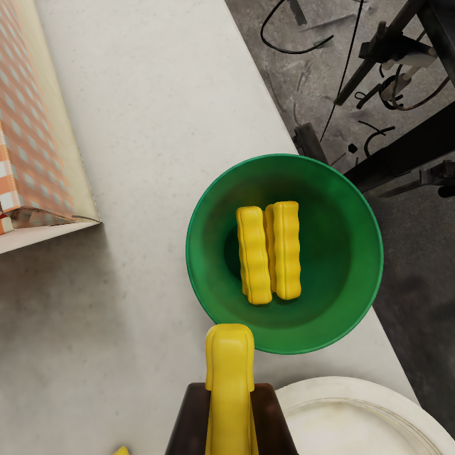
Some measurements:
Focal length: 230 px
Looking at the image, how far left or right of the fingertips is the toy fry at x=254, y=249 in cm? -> Right: 1.3 cm
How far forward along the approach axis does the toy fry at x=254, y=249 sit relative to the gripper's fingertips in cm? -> 5.3 cm
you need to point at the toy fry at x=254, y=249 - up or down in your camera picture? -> Up
